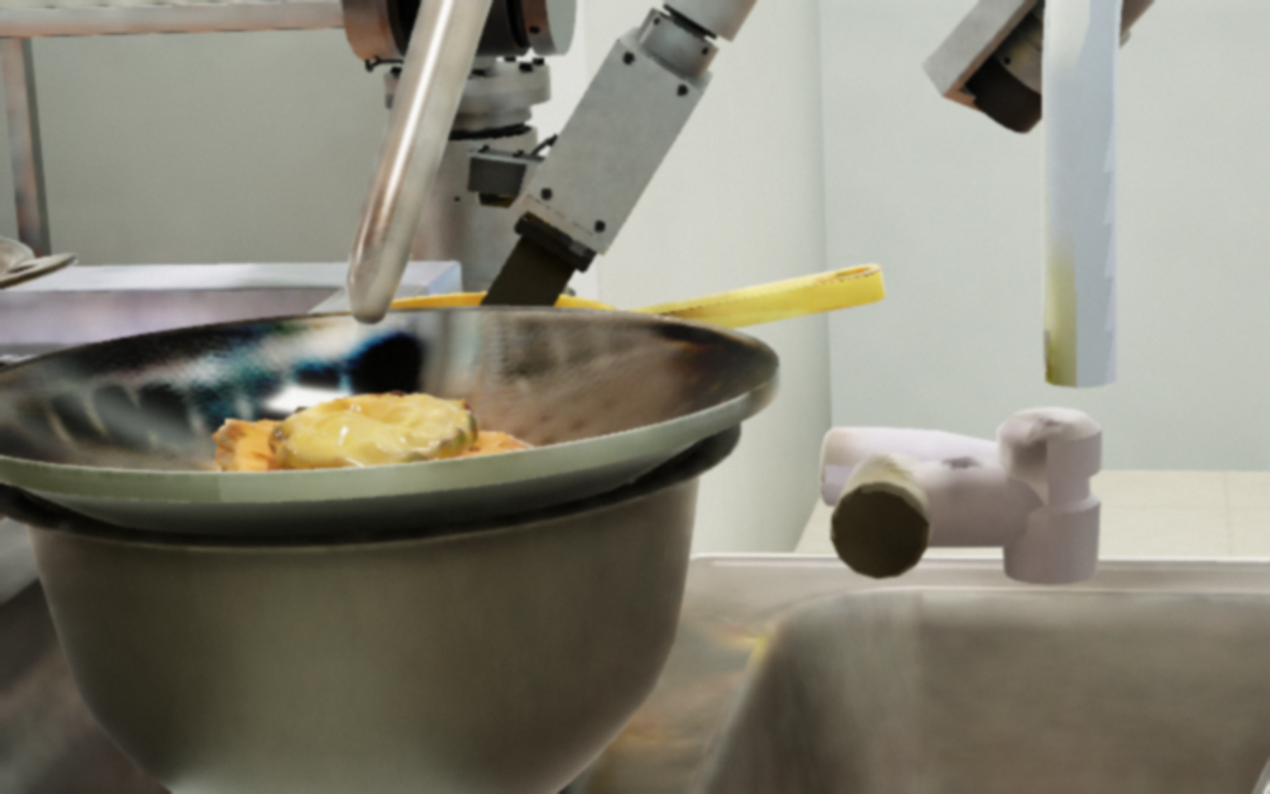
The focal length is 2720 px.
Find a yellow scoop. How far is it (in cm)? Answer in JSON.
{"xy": [812, 296], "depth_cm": 122.5}
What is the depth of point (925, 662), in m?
1.272
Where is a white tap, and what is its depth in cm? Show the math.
Pixel: (1026, 502)
Endpoints: (820, 496), (1097, 496)
Size in pixels = 1097 - 820 = 277 px
Physical size ≈ 8.7 cm
Depth = focal length * physical size / size in pixels = 2720 * 8.7 / 277 = 85.4 cm
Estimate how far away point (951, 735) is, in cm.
126.9
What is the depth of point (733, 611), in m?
1.252
